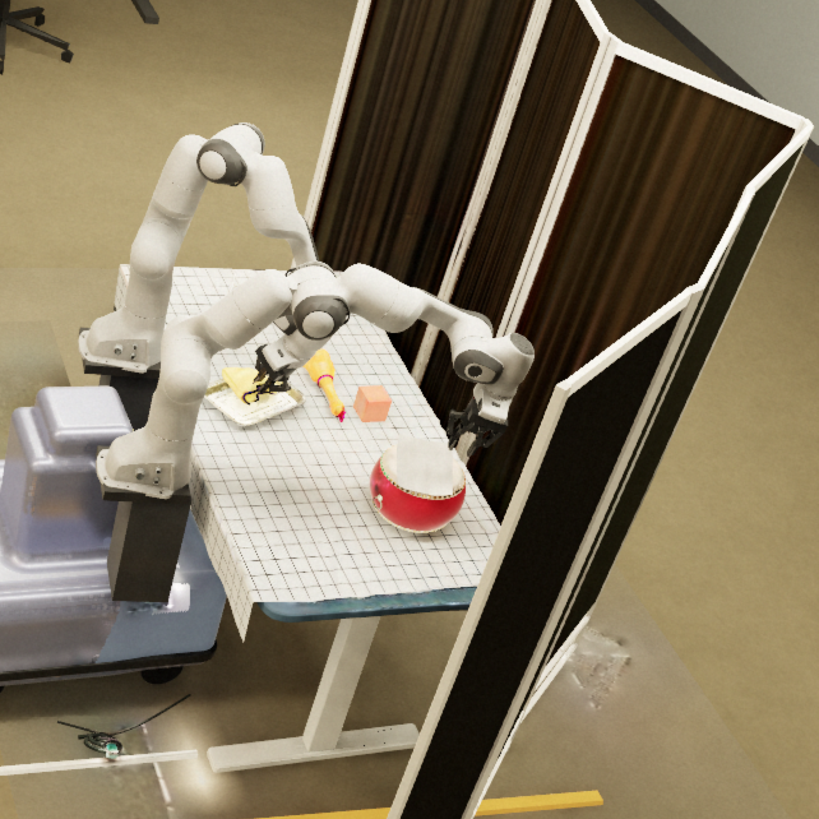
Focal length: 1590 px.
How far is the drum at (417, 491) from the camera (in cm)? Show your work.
Real size ~ 23.2 cm
Endpoints: (370, 481), (464, 502)
Apparent size = sqrt((464 - 370)**2 + (502 - 481)**2) = 96 px
Depth = focal length * real size / apparent size = 1590 * 23.2 / 96 = 384.2 cm
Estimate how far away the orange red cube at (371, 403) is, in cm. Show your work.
Real size ~ 10.5 cm
Endpoints: (353, 403), (391, 403)
Apparent size = 391 - 353 = 38 px
Depth = focal length * real size / apparent size = 1590 * 10.5 / 38 = 439.3 cm
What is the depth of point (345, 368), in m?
4.35
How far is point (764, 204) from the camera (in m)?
3.69
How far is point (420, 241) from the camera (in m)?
4.86
